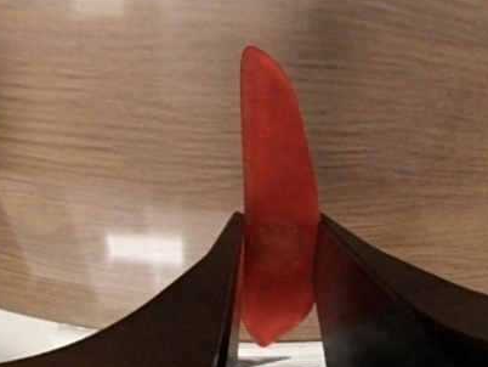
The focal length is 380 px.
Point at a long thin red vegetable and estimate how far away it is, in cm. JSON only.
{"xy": [279, 218], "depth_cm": 9.8}
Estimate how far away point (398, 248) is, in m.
0.183
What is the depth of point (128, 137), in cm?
14.4
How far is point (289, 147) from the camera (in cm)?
9.0
